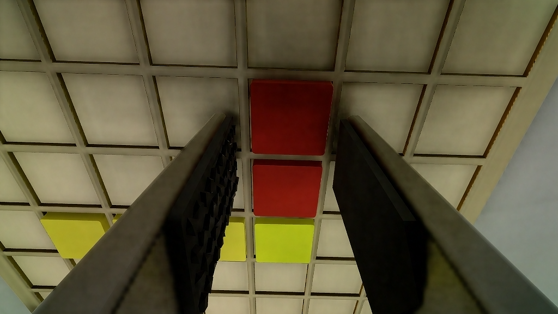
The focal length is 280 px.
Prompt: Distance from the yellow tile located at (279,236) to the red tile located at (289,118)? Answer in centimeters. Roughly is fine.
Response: about 6 centimeters

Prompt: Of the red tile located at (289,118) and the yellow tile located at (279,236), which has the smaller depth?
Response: the red tile

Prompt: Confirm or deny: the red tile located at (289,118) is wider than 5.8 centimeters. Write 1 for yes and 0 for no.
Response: 0

